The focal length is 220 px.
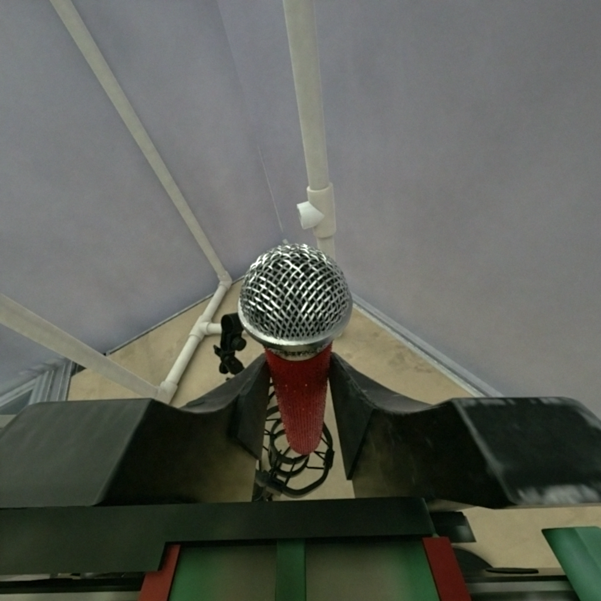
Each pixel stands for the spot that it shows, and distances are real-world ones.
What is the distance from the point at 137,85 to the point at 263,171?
0.31 m

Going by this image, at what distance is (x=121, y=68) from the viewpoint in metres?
0.42

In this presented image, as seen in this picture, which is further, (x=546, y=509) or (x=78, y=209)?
(x=78, y=209)

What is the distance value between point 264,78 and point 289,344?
60.1 centimetres

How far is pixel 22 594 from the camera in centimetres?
2.5

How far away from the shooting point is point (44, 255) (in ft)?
1.64

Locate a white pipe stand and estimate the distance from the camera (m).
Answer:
(95, 363), 0.344 m

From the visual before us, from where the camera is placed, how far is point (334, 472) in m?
0.34

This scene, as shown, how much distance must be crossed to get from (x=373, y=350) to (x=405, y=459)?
44.3 cm

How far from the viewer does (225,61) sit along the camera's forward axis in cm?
49.5

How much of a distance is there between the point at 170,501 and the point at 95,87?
0.69m

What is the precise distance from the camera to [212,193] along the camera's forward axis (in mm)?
618

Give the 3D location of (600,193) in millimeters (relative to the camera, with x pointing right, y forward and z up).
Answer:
(252, 185, 90)

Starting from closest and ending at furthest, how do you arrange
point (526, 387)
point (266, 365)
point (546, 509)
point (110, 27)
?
point (266, 365) → point (546, 509) → point (526, 387) → point (110, 27)

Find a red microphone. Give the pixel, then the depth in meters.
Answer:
(300, 284), 0.079 meters

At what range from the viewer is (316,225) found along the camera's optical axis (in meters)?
0.31

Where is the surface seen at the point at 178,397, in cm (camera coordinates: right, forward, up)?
(-27.2, 48.7, -21.4)

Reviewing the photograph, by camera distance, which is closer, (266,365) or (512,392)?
(266,365)

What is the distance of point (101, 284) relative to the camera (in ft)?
1.93

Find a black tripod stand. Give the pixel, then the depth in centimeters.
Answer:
(264,479), 21.7 centimeters
